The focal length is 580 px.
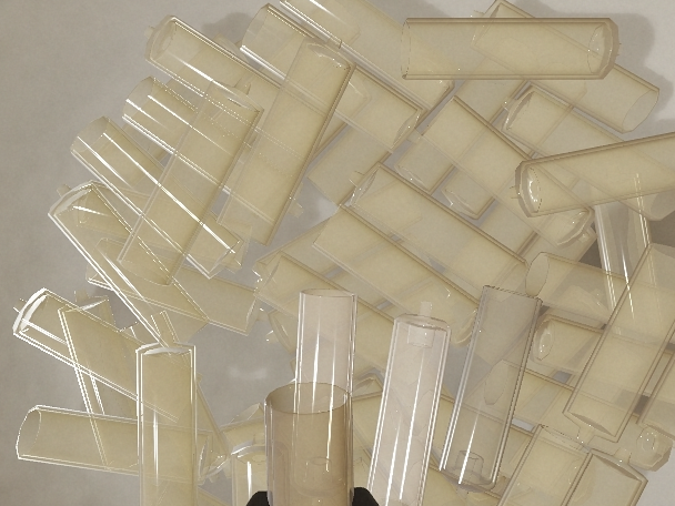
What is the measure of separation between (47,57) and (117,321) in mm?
78

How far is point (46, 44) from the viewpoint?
0.151m

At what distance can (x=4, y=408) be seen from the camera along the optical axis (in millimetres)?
161

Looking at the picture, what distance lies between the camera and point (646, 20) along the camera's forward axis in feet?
0.532

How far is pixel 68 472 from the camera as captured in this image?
0.169 meters

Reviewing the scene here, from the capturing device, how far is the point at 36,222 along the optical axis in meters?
0.164

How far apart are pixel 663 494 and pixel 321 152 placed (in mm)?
145

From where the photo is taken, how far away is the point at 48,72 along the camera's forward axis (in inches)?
6.06

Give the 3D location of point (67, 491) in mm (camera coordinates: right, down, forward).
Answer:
(-79, 70, 167)

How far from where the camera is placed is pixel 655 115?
0.172 metres

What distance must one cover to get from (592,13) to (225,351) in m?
0.146

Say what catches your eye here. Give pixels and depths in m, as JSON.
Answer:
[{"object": "translucent vial", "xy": [160, 463], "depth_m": 0.137}]

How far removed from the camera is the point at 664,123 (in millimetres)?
171

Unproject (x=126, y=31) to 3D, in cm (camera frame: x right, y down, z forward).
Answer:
(-5.9, -6.2, 15.9)
